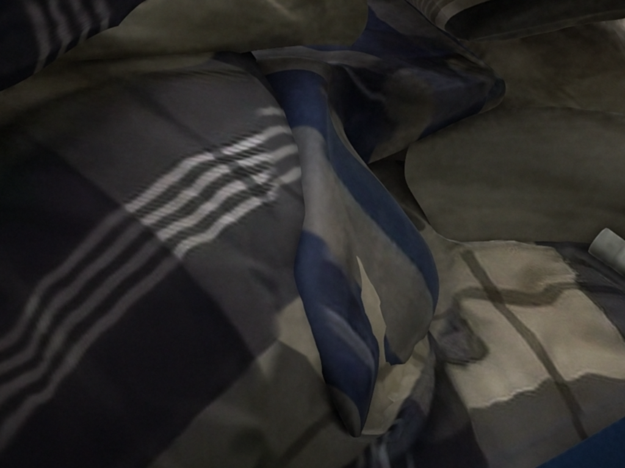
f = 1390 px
Depth-wise, the crumpled blue patterned cloth at (336, 131) exceeds the point at (24, 374) by 23.0 centimeters.
From where the picture was taken, the point at (294, 19) is about 80.1 centimeters away.
Seen from the camera, the point at (205, 194) lies at a depth of 69.2 centimeters.
